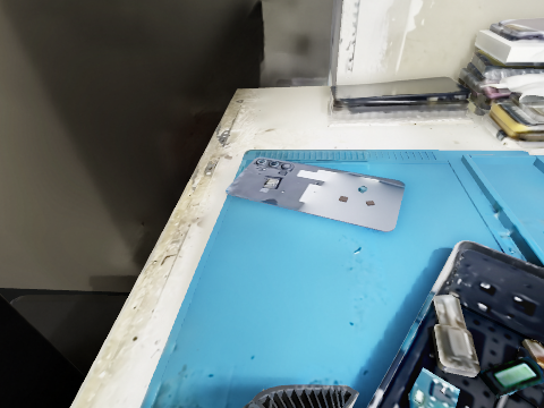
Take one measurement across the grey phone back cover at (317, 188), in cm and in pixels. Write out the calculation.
Actual size ≈ 15.0 cm
Endpoints: (242, 171), (399, 208)
Size in pixels = √((399 − 242)² + (208 − 171)²) = 161 px
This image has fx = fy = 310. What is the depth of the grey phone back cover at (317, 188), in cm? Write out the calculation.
Distance = focal length × actual size ÷ size in pixels = 310 × 15.0 ÷ 161 = 28.9 cm
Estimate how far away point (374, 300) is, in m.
0.19
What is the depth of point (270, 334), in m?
0.17
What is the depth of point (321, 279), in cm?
20.3
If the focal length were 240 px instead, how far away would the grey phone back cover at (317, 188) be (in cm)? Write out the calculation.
Distance = focal length × actual size ÷ size in pixels = 240 × 15.0 ÷ 161 = 22.4 cm
